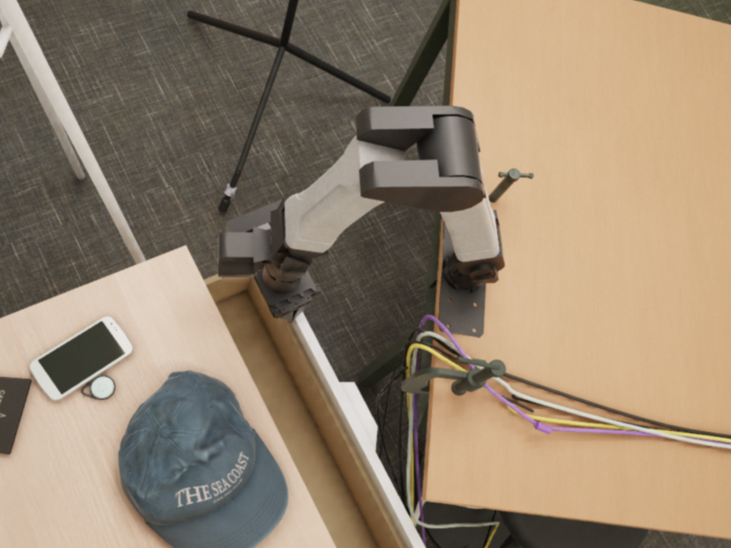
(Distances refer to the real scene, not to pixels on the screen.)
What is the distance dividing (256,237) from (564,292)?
0.490 metres

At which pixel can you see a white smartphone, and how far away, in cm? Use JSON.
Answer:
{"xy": [76, 356], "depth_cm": 99.3}

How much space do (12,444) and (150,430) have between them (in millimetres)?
189

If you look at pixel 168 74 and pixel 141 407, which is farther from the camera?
pixel 168 74

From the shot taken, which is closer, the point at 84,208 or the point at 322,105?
the point at 84,208

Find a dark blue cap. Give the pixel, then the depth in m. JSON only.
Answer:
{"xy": [182, 462], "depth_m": 0.912}

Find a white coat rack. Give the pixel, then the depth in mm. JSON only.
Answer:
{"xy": [53, 93], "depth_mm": 881}

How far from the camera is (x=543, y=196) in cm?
116.6

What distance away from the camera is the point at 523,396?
102.2 centimetres

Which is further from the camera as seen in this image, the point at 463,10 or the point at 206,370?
the point at 463,10

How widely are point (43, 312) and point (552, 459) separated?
0.745m

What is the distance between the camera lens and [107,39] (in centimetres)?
193.1

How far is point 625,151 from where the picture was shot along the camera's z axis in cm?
123.5

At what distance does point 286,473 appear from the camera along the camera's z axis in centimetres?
102.0

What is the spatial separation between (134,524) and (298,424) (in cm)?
34.4

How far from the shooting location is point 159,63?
194.6cm

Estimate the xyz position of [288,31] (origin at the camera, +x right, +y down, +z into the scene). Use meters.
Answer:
(-0.179, -0.562, 1.671)

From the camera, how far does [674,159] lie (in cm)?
125.2

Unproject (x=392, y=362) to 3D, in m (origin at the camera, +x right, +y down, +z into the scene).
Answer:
(0.057, 0.189, 1.538)

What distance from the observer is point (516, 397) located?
102.9 centimetres
